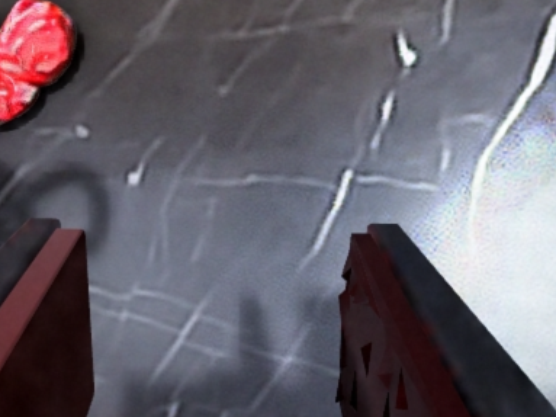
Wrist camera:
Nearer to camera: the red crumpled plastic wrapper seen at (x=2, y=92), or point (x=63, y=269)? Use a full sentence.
Looking at the red crumpled plastic wrapper seen at (x=2, y=92) and point (x=63, y=269), what sits nearer the lens is point (x=63, y=269).
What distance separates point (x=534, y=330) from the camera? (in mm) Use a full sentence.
Relative to the camera, point (x=534, y=330) sits at a depth of 260 mm.
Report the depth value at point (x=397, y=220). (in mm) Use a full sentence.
The range from the camera to point (x=397, y=220) is 274 mm.
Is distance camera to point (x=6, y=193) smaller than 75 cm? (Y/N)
Y
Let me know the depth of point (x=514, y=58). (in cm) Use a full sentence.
The estimated depth of point (x=514, y=58) from the camera is 27.1 cm.
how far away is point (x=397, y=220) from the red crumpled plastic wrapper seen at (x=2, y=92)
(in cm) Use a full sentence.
Going straight from the red crumpled plastic wrapper seen at (x=2, y=92) to point (x=397, y=220) covers 17.1 cm.
